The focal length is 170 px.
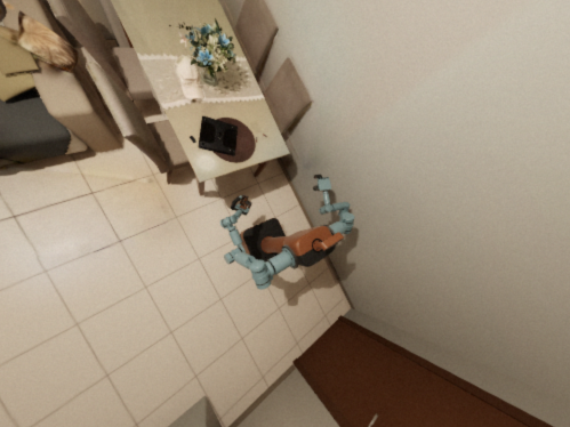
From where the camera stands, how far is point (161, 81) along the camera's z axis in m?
1.268

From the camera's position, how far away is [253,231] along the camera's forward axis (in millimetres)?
1935

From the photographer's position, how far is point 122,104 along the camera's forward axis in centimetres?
101.6

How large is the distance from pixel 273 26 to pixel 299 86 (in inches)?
22.23

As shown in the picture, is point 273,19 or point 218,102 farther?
point 273,19

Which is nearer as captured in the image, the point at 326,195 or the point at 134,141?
the point at 134,141

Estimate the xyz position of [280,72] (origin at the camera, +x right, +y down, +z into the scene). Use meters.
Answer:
(-0.043, -1.302, 1.632)

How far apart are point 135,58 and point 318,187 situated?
6.494 ft

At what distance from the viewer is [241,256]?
3.639 feet

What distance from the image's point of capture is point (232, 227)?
4.031 feet

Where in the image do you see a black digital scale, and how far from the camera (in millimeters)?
[217, 131], 1361 millimeters

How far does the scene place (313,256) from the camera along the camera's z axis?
1105 millimetres

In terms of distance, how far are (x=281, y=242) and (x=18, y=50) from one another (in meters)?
2.153

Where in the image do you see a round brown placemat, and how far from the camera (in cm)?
[243,138], 146.4 cm

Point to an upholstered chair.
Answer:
[160, 144]

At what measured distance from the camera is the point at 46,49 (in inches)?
44.66

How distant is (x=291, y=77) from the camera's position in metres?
1.592

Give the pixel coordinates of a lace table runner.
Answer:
(241, 81)

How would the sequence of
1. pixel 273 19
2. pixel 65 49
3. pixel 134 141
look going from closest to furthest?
pixel 134 141 → pixel 65 49 → pixel 273 19

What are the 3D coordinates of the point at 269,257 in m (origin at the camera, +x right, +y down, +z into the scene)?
(-0.181, 0.504, 1.962)

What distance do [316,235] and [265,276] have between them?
1.353 feet
